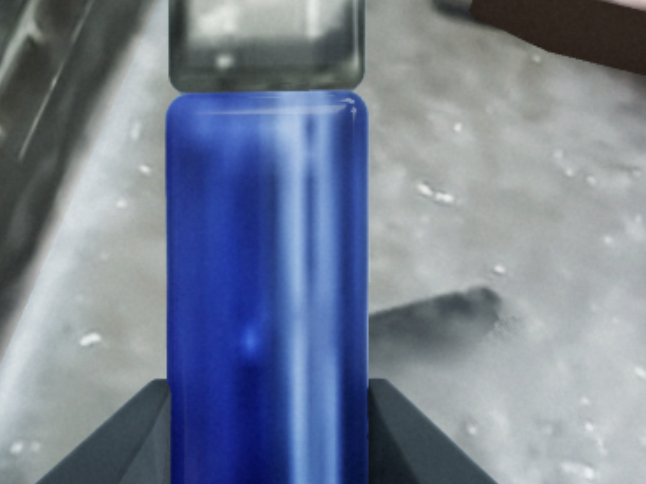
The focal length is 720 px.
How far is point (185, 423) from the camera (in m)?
0.084
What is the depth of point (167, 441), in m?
0.082
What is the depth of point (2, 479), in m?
0.172
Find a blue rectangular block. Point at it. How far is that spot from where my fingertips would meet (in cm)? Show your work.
Where the fingertips would meet: pixel (270, 418), depth ≈ 9.2 cm
Blue rectangular block: pixel (278, 14), depth ≈ 8.2 cm
Forward = object depth − fingertip depth = 8.2 − 9.2 = -1.0 cm
Right of the fingertips ≈ 0.1 cm
Down from the fingertips ≈ -4.9 cm
Straight-line distance = √(forward² + right² + down²) = √((-1.0)² + 0.1² + (-4.9)²) = 5.0 cm
